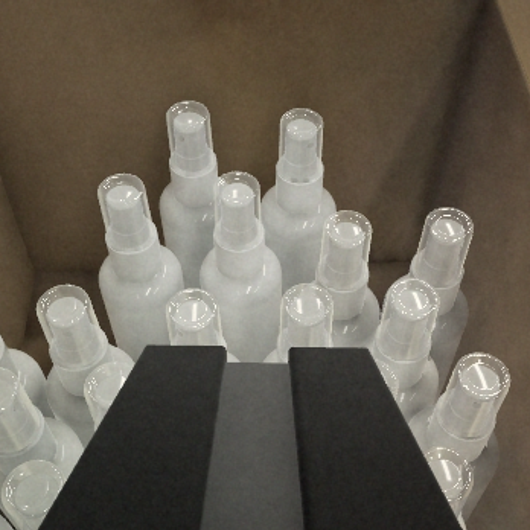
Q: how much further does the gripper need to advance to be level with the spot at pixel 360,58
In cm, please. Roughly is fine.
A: 32 cm
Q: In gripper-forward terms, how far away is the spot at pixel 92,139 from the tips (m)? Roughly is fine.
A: 0.35 m
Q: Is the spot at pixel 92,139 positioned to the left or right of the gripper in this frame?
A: left
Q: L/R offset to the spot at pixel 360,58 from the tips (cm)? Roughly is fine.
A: right by 5 cm
